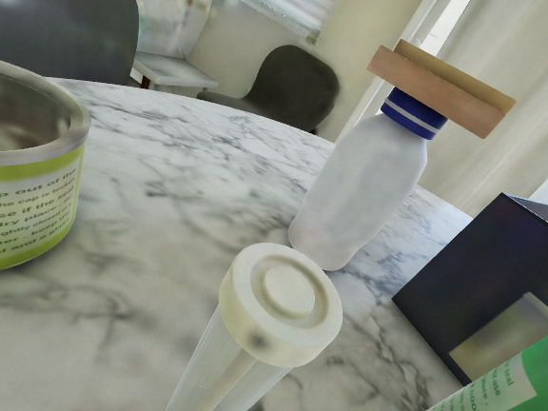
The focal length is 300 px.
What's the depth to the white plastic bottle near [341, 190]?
Around 0.196 metres.
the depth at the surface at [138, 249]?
Around 0.173 metres.
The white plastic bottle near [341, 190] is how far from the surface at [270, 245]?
Around 0.119 metres.
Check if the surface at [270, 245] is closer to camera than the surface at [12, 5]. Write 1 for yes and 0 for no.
1
